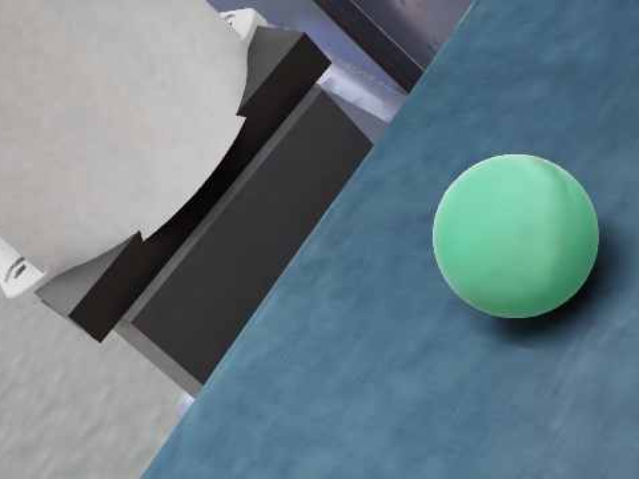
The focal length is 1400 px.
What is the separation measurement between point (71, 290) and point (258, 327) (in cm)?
12.2

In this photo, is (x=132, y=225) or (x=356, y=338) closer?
(x=356, y=338)

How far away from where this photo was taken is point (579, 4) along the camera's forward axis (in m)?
0.55

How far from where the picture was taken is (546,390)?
1.390ft

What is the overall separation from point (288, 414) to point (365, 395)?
0.117 feet

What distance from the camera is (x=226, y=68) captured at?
653 mm

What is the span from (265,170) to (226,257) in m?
0.04

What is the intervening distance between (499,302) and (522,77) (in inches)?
5.74

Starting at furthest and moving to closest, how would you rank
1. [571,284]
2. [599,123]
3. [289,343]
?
1. [289,343]
2. [599,123]
3. [571,284]

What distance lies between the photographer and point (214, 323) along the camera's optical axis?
25.40 inches

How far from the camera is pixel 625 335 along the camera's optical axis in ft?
1.37

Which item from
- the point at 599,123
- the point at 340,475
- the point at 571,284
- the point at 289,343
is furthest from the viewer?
the point at 289,343

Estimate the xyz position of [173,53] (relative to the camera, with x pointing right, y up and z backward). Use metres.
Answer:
(-0.066, 0.084, -0.632)

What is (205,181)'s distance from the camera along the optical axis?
2.097 feet

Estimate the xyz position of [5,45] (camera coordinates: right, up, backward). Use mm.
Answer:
(-132, 82, -588)

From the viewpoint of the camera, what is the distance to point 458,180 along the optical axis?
434 mm

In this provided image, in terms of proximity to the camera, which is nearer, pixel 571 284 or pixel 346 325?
pixel 571 284

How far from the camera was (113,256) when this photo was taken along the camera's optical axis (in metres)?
0.63

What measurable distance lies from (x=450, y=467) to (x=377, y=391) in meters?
0.05

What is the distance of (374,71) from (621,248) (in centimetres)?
40.5

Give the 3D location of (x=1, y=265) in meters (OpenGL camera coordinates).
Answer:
(-0.158, -0.013, -0.693)

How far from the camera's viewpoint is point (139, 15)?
0.63m

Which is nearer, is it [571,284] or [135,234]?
[571,284]
